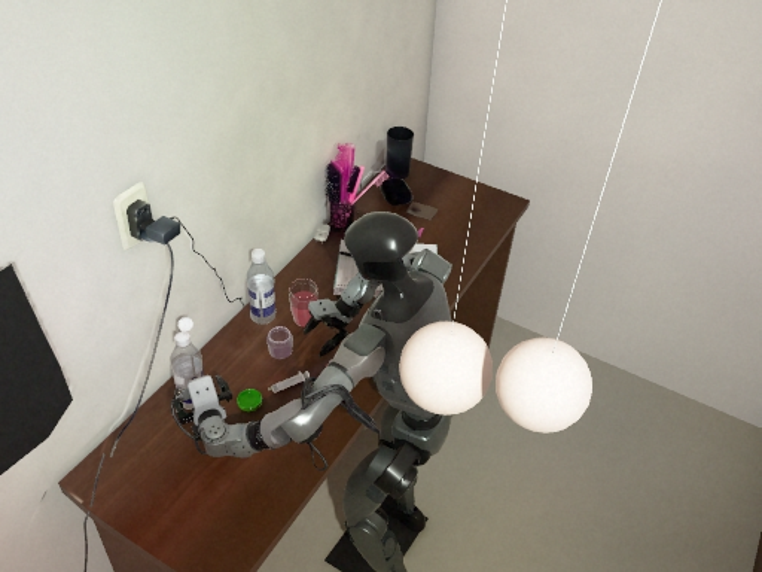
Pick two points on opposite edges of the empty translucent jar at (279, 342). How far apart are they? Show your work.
Actual size ≈ 8.0 cm
Edges: (279, 326), (279, 358)
Size in the image = 358 − 326 = 32 px
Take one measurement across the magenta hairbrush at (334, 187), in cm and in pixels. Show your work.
Actual size ≈ 12.7 cm
Edges: (334, 160), (334, 204)
Size in the image = 204 − 160 = 44 px
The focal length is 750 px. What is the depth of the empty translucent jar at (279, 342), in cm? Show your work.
Distance from the camera = focal length × actual size ÷ size in the image = 750 × 8.0 ÷ 32 = 187.5 cm
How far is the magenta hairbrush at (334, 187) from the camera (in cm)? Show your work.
Distance from the camera = focal length × actual size ÷ size in the image = 750 × 12.7 ÷ 44 = 216.5 cm
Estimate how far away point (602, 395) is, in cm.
278.5
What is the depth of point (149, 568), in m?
1.664
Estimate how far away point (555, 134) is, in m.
2.449
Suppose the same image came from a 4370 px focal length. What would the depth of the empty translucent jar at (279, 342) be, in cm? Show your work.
Distance from the camera = focal length × actual size ÷ size in the image = 4370 × 8.0 ÷ 32 = 1092.5 cm
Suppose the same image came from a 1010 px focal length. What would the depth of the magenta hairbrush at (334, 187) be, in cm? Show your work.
Distance from the camera = focal length × actual size ÷ size in the image = 1010 × 12.7 ÷ 44 = 291.5 cm
